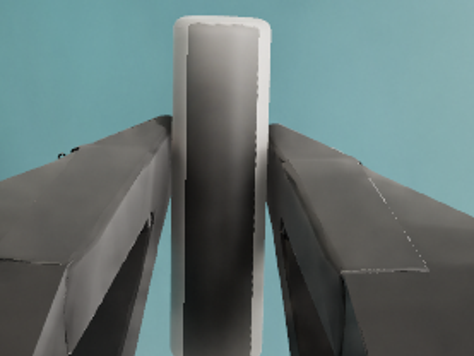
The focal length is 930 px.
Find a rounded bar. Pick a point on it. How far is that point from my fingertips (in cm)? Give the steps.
Where the fingertips would meet: pixel (220, 149), depth ≈ 16.2 cm
Rounded bar: pixel (211, 183), depth ≈ 14.9 cm
Ahead = object depth − fingertip depth = 14.9 − 16.2 = -1.3 cm
Right of the fingertips ≈ -0.1 cm
Down from the fingertips ≈ 0.5 cm
Total distance = √(ahead² + right² + down²) = √((-1.3)² + (-0.1)² + 0.5²) = 1.4 cm
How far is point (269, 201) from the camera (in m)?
0.158
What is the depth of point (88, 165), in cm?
12.6
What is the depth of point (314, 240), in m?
0.107
